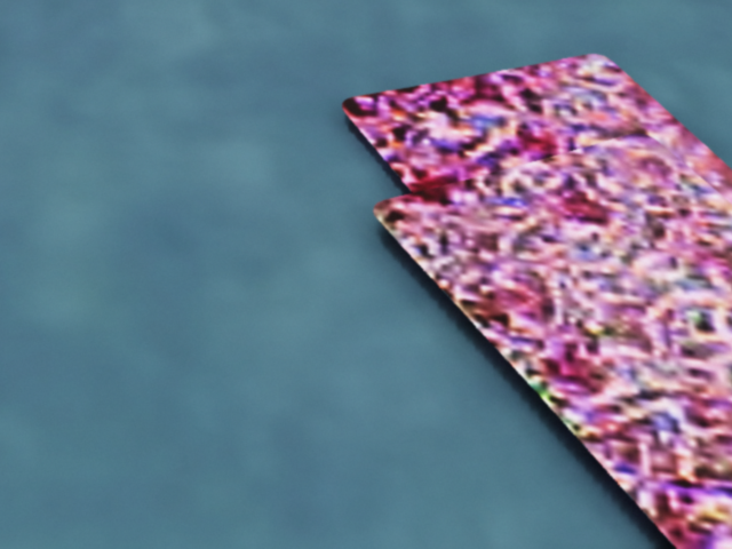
camera to the spot at pixel (480, 540) distance pls
(1) 400mm
(2) 199mm
(2) 199mm
Which has the lower depth value, the spot at pixel (403, 292) or the spot at pixel (729, 165)?
(1) the spot at pixel (403, 292)
(2) the spot at pixel (729, 165)
(1) the spot at pixel (403, 292)
Let me check the distance from the spot at pixel (403, 292) to the spot at pixel (501, 150).
(1) 40mm
(2) 19mm
(1) 40mm
Depth reading at the spot at pixel (31, 9)?
(1) 495mm
(2) 1471mm
(3) 288mm
(4) 854mm
(3) 288mm
Judging from the image, how far is the spot at pixel (487, 8) from the spot at pixel (480, 540)?
(1) 93mm
(2) 138mm
(2) 138mm
Pick the farther one: the spot at pixel (487, 8) or the spot at pixel (501, 150).
(1) the spot at pixel (501, 150)
(2) the spot at pixel (487, 8)
(2) the spot at pixel (487, 8)
How far does the spot at pixel (295, 42) lie from the point of view of this shot?
(1) 555mm
(2) 288mm
(2) 288mm
Estimate, in the real 3D scene, the distance from the spot at pixel (31, 9) to the spot at pixel (729, 165).
(1) 61mm
(2) 129mm
(3) 271mm
(2) 129mm
